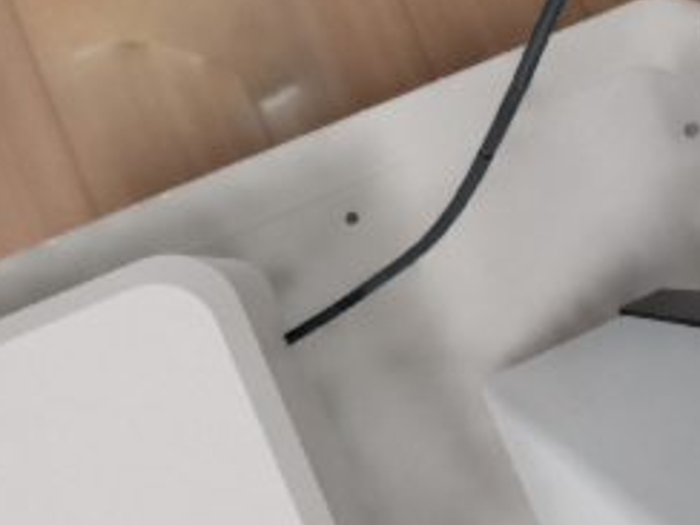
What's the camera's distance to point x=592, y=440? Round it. Estimated at 31 centimeters.
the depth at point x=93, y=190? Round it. It's 106 centimeters away.
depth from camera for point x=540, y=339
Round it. It's about 51 centimeters away.
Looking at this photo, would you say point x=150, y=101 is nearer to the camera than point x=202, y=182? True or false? false
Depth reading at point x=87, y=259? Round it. I'd estimate 51 centimeters.
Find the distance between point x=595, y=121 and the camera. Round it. It's roughly 51 centimeters from the lens.
